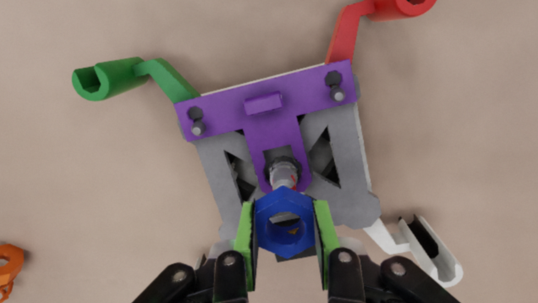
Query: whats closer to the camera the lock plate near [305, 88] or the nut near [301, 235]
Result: the nut
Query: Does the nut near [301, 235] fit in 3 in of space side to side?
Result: yes
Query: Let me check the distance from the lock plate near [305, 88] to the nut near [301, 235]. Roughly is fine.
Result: approximately 9 cm
